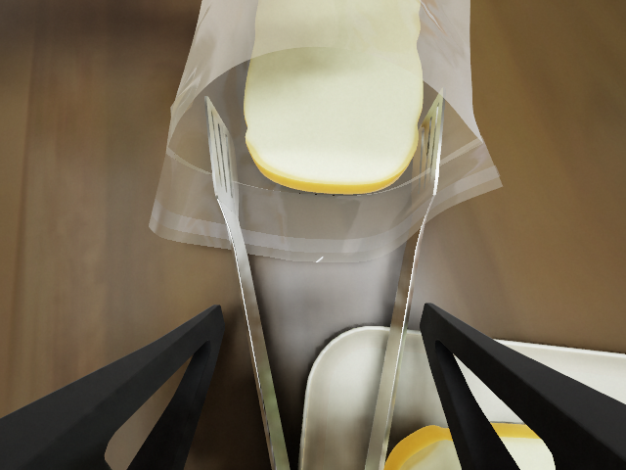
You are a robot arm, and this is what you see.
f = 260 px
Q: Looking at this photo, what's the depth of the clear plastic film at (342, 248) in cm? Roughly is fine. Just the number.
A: 14
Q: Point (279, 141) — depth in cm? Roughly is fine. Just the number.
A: 15
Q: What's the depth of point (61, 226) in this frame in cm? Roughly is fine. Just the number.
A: 16
